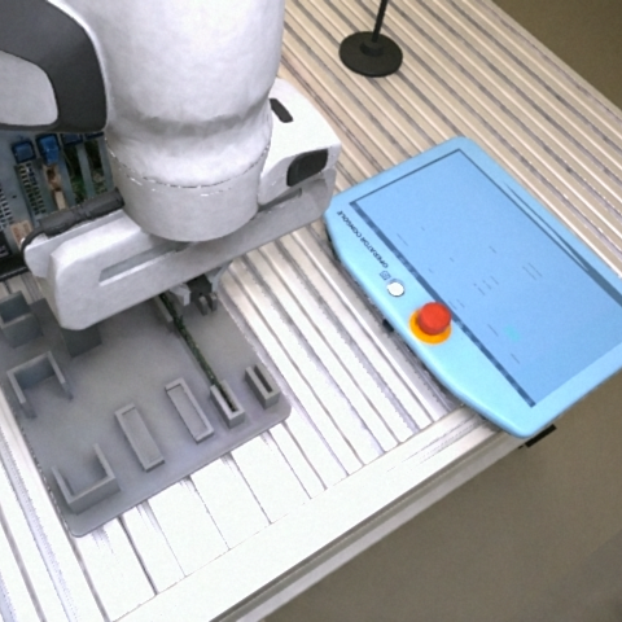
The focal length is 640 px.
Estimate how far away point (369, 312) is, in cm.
63.3
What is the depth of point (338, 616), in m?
1.113
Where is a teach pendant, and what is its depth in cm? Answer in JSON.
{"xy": [412, 244], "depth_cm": 63.5}
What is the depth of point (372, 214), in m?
0.651
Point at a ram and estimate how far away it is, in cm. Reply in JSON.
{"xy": [167, 306], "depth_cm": 58.6}
